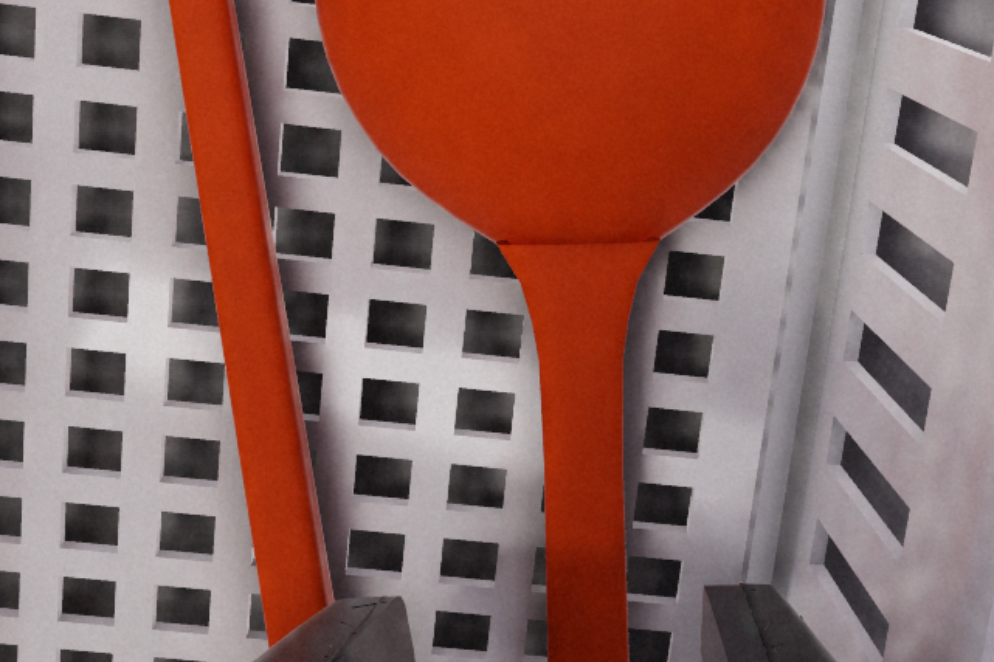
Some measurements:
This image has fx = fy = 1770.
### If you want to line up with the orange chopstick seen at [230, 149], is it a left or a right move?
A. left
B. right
A

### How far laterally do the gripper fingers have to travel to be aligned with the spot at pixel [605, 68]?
0.2 in right

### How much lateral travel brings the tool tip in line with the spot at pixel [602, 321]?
0.2 in right

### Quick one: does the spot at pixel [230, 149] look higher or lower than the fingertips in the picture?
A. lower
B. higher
B

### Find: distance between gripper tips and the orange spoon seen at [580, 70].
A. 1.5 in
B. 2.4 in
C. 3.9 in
A

